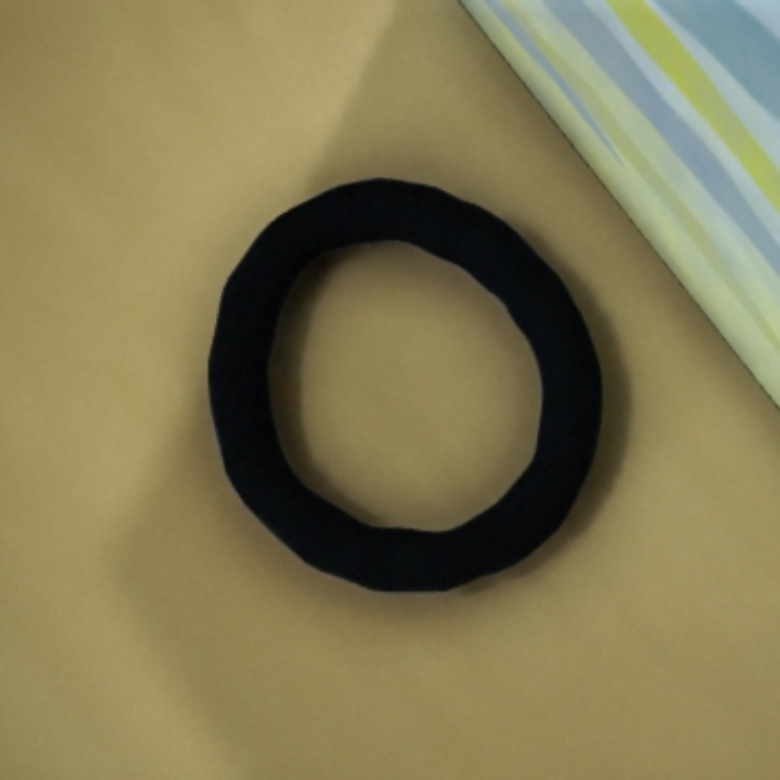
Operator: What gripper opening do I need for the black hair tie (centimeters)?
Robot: About 5.4 cm.
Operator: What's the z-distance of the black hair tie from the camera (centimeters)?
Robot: About 27.5 cm.
